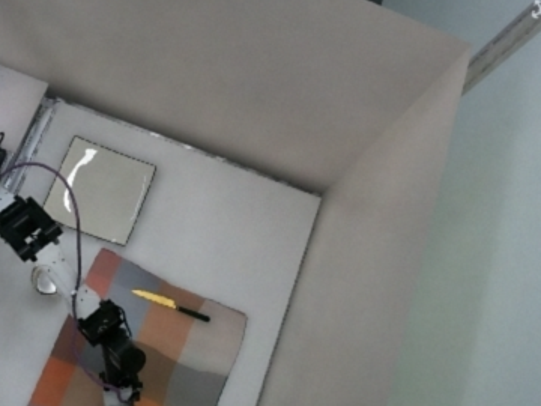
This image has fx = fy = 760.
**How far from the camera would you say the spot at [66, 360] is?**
1.72 metres from the camera.

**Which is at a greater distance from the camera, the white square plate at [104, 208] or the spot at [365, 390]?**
The white square plate at [104, 208], I'd say.

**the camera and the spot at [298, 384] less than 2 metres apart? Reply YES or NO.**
YES

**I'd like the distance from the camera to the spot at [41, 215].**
1.44 metres, roughly.

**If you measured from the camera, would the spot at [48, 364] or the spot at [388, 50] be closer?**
Should be the spot at [388, 50].

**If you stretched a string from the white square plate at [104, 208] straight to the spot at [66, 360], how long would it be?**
I'd say 0.36 metres.

